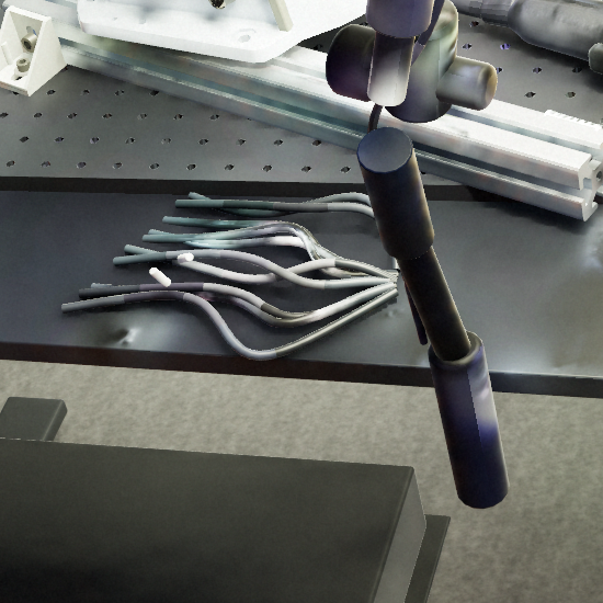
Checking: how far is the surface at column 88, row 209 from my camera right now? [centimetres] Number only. 121
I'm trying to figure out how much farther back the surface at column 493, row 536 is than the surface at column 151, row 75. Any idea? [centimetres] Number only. 66
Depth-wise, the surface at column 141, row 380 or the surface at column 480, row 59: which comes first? surface at column 480, row 59
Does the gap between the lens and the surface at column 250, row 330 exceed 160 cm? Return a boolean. False
